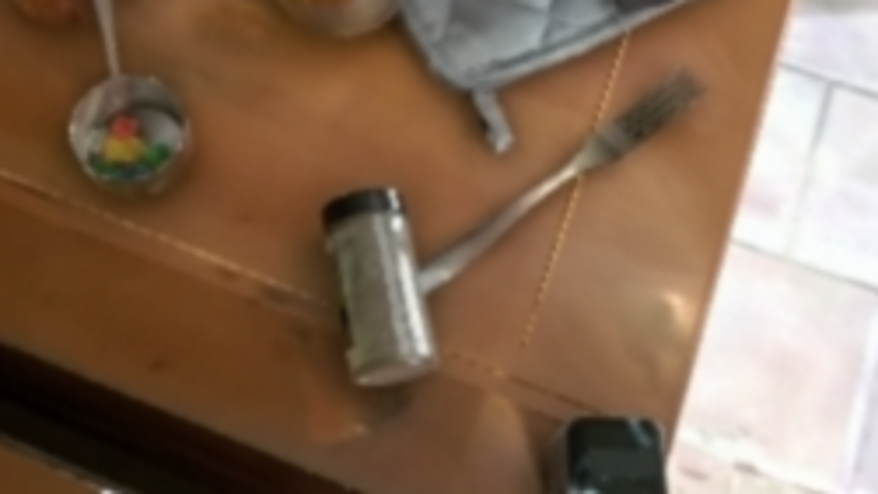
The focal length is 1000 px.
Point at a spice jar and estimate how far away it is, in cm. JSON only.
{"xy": [383, 271], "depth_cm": 48.0}
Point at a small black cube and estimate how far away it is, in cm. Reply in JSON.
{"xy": [617, 450], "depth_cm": 43.6}
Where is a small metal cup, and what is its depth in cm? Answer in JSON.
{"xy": [96, 106], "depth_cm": 54.9}
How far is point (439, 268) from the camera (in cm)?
52.3
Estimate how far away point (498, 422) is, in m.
0.496
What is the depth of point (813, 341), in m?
1.390
